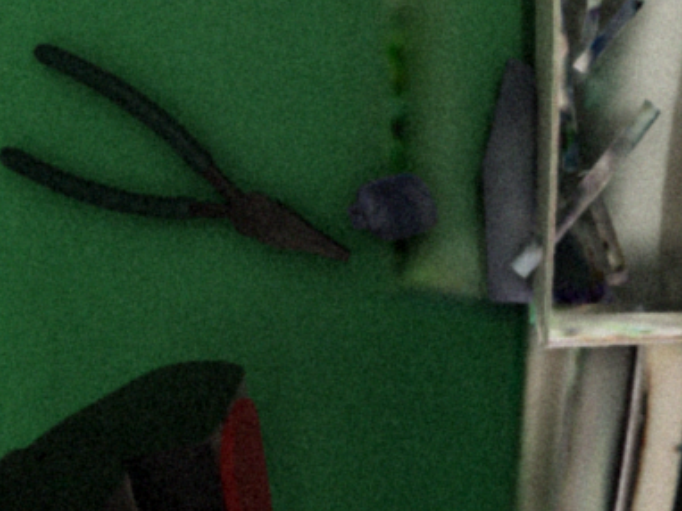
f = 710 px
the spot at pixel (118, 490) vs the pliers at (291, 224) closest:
spot at pixel (118, 490)
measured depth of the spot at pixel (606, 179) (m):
0.22
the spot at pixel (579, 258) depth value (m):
0.24
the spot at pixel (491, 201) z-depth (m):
0.24
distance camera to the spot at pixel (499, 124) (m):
0.24
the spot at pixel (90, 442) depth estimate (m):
0.12
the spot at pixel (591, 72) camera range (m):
0.23
